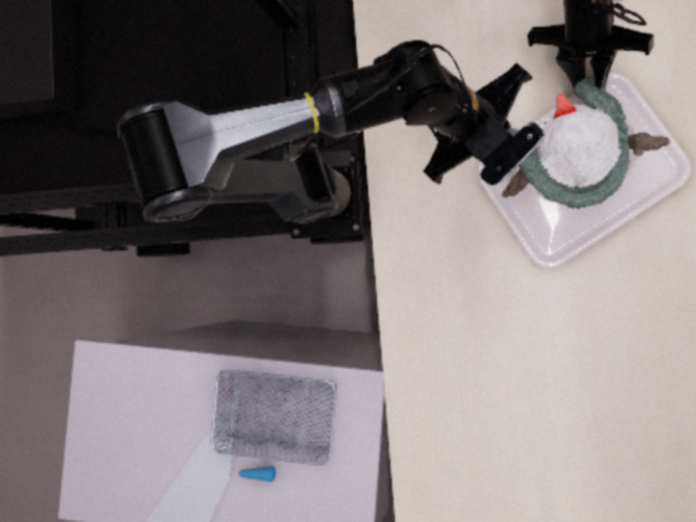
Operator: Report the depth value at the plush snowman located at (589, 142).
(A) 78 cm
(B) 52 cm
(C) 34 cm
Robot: (A)
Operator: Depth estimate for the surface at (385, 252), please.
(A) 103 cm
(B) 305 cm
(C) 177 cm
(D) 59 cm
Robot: (A)
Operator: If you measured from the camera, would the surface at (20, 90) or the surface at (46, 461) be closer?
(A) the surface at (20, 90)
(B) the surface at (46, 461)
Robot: (A)
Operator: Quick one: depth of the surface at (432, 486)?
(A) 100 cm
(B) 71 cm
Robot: (A)
